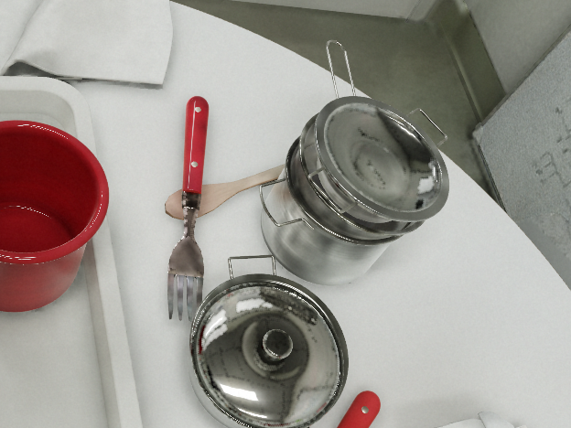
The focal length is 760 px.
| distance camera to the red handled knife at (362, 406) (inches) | 19.0 |
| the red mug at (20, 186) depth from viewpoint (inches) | 18.4 |
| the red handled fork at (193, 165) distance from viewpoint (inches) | 21.1 |
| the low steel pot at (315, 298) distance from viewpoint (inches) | 19.0 |
